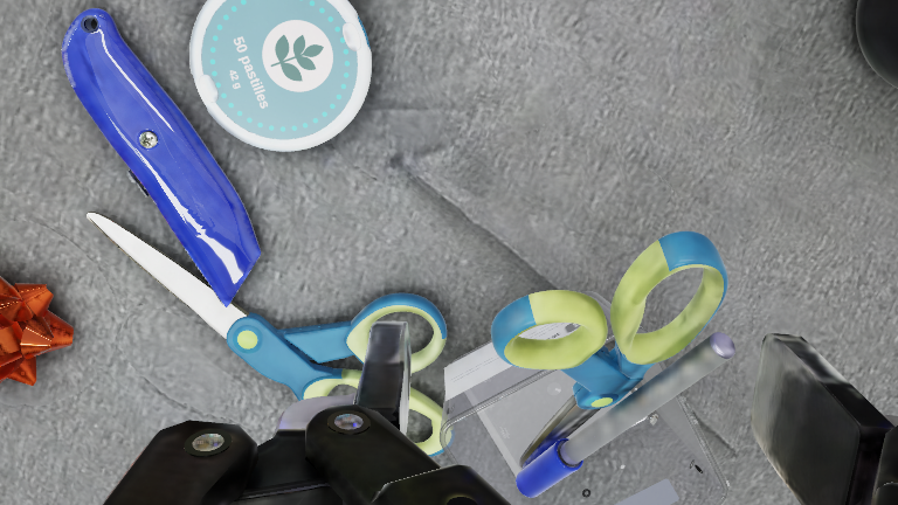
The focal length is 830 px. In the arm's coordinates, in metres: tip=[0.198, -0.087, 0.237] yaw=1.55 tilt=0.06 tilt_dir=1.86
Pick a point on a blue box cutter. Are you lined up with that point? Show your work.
Blue box cutter: at (200, 199)
Spot straight below the gripper: (473, 162)
Error right in the image ≈ -0.125 m
Error up in the image ≈ -0.021 m
Image right, in the arm's axes = (cos(yaw), sin(yaw)) = (cos(1.55), sin(1.55)) = (0.021, 1.000)
Image up, in the arm's axes = (-sin(yaw), cos(yaw)) = (-1.000, 0.021)
Move = error right · image right + error up · image up = -0.125 · (0.021, 1.000) + (-0.021) · (-1.000, 0.021) = (0.018, -0.125) m
New position = tip + move = (0.198, -0.087) + (0.018, -0.125) = (0.216, -0.212) m
Distance to move = √(0.018² + (-0.125)²) = 0.126 m
Lined up (within 0.02 m)? 0.126 ≥ 0.02, so no
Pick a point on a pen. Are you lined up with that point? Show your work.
Pen: at (594, 437)
Spot straight below the gripper: (473, 162)
Error right in the image ≈ 0.056 m
Error up in the image ≈ -0.116 m
Image right, in the arm's axes = (cos(yaw), sin(yaw)) = (cos(1.55), sin(1.55)) = (0.021, 1.000)
Image up, in the arm's axes = (-sin(yaw), cos(yaw)) = (-1.000, 0.021)
Move = error right · image right + error up · image up = 0.056 · (0.021, 1.000) + (-0.116) · (-1.000, 0.021) = (0.117, 0.054) m
New position = tip + move = (0.198, -0.087) + (0.117, 0.054) = (0.315, -0.033) m
Distance to move = √(0.117² + 0.054²) = 0.129 m
Lined up (within 0.02 m)? 0.129 ≥ 0.02, so no
